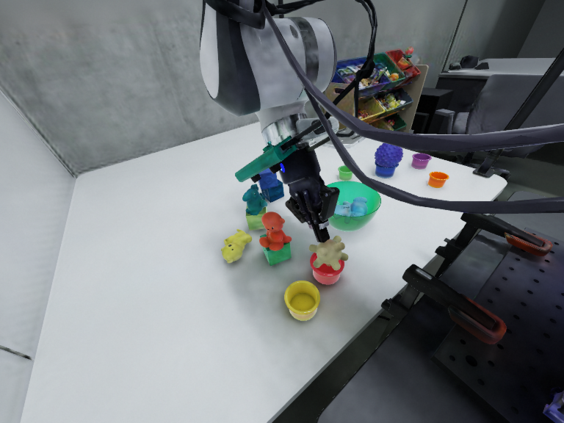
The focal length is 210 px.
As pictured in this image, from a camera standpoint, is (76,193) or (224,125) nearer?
(76,193)

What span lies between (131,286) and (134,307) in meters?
0.061

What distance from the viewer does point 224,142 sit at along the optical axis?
44.65 inches

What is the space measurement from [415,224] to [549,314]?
0.307m

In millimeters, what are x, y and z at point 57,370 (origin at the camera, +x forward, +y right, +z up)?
(357, -384, -272)

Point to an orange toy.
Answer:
(276, 235)

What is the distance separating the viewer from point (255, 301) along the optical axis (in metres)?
0.419

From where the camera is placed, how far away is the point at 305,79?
0.141 metres

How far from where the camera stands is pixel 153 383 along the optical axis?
1.082 feet

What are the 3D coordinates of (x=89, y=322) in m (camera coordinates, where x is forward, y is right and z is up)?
(0.419, -0.387, -0.222)

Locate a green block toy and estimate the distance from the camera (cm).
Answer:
[279, 258], 47.6 cm

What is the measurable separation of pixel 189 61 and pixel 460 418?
138.7 cm

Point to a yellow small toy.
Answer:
(239, 243)

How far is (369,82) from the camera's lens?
4.732 feet

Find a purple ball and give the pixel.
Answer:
[383,156]

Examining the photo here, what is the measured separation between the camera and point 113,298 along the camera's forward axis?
17.91 inches

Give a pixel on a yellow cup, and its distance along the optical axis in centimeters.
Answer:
(308, 293), 41.2 centimeters

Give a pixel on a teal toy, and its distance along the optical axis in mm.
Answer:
(254, 206), 533 mm

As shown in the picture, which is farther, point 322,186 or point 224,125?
point 224,125

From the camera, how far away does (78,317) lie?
1.405 ft

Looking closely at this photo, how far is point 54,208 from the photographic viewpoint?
2.217 ft

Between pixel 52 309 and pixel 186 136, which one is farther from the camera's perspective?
pixel 186 136

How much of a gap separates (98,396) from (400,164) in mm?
980
